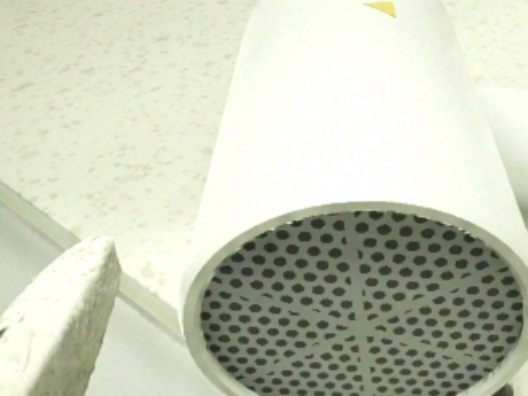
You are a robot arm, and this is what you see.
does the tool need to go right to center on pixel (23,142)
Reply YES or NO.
NO
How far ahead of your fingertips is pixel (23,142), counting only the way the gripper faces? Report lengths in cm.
9.7
